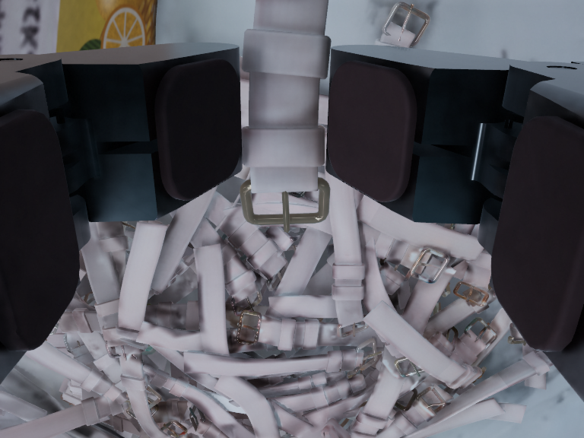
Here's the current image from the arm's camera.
Operator: Which has more distance from the camera: the spot at pixel (80, 85) or the pale pink strap near (294, 26)? Answer in a sentence.
Robot: Of the pair the pale pink strap near (294, 26) and the spot at pixel (80, 85), the one farther out is the pale pink strap near (294, 26).
Operator: distance from the pale pink strap near (294, 26) to the spot at pixel (444, 268)? Answer in a sentence.
Robot: The direct distance between the pale pink strap near (294, 26) and the spot at pixel (444, 268) works out to 10.8in.
Operator: Need depth of the spot at pixel (239, 272) from the camera. Answer in a sentence.
Robot: The camera depth at the spot at pixel (239, 272) is 15.2in.
